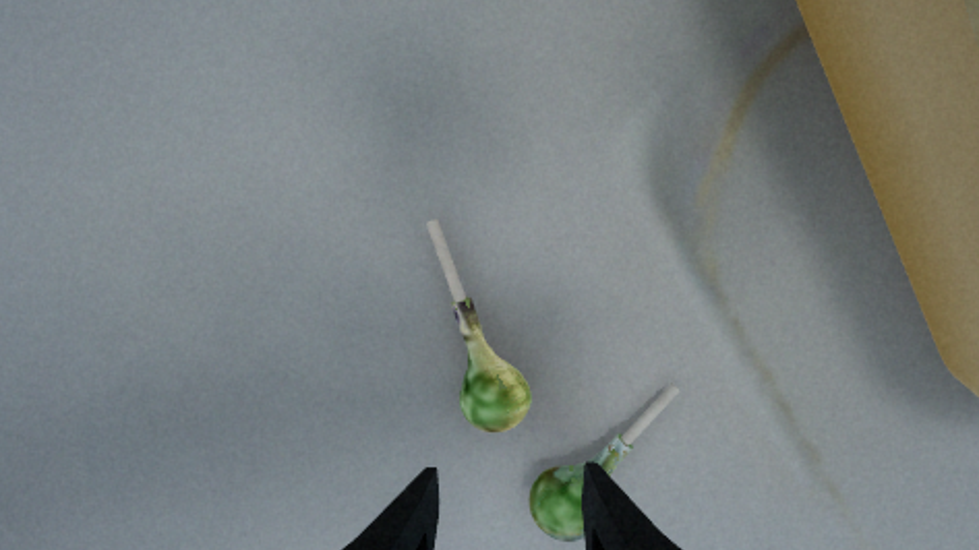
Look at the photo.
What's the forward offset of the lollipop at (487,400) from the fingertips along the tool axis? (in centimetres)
Approx. 4cm.

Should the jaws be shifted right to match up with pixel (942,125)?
Yes.

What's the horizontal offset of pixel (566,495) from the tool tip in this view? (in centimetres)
Right: 2cm.

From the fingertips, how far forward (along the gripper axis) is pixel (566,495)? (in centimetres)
Approx. 4cm.

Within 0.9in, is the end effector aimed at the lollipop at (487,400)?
Yes.

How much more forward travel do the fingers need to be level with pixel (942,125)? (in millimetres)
Approx. 12mm.

